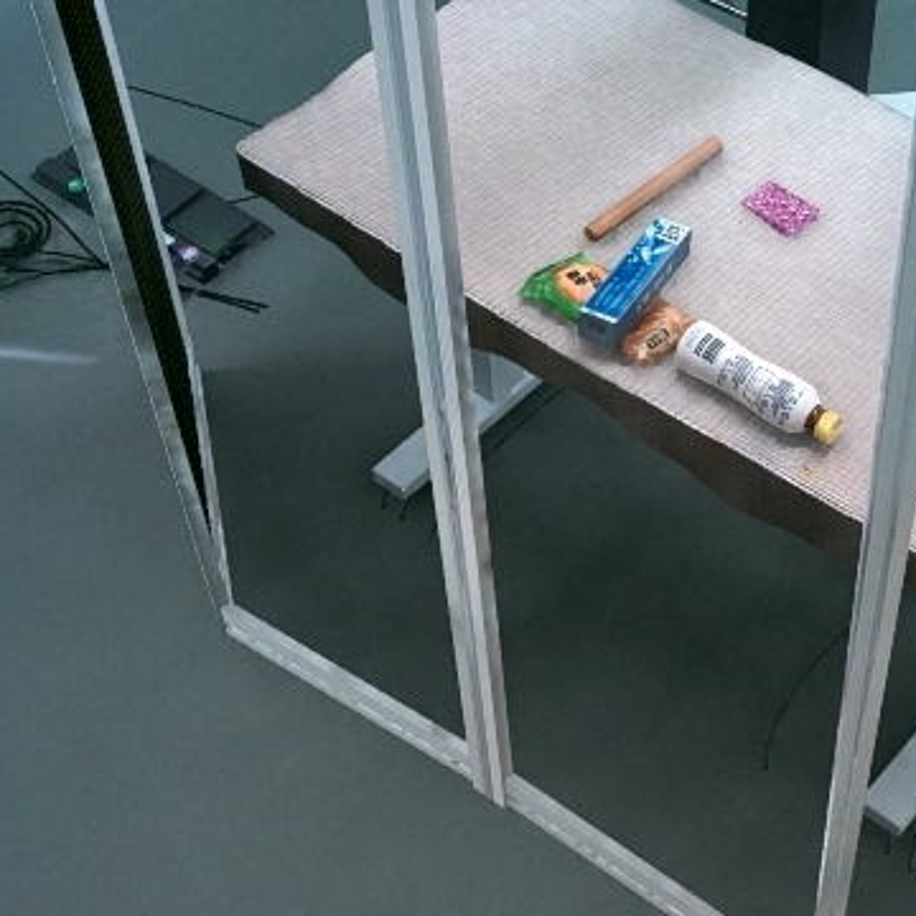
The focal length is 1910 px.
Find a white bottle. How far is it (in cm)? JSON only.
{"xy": [769, 400], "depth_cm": 218.6}
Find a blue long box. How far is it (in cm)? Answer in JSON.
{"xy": [604, 321], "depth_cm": 224.3}
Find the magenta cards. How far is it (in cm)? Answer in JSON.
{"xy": [797, 212], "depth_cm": 245.0}
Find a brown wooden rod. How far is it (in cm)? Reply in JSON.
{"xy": [622, 212], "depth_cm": 242.1}
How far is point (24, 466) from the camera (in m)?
3.024
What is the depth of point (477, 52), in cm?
265.7
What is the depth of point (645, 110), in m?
2.585
